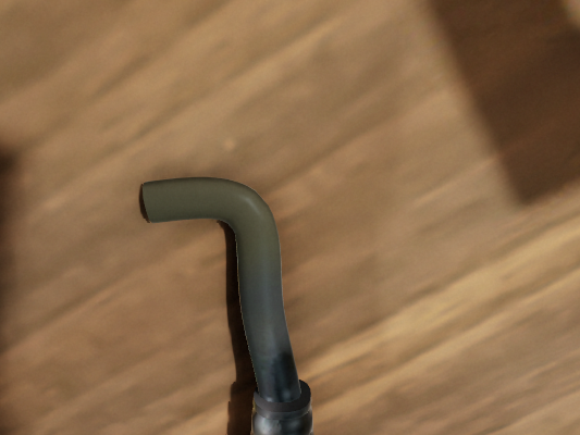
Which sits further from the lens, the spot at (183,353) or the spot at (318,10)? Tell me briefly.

The spot at (183,353), it's more distant.

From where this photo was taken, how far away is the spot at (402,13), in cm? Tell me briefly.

7.9 centimetres, roughly.

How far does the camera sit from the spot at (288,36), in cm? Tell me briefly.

Around 8.0 centimetres.

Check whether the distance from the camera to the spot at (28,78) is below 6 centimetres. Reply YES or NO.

NO

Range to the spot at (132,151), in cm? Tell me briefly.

8.8 centimetres or so.

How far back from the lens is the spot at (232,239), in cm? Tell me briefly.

Roughly 9.5 centimetres from the viewpoint.

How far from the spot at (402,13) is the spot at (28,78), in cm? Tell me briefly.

Best guess: 4.9 centimetres.

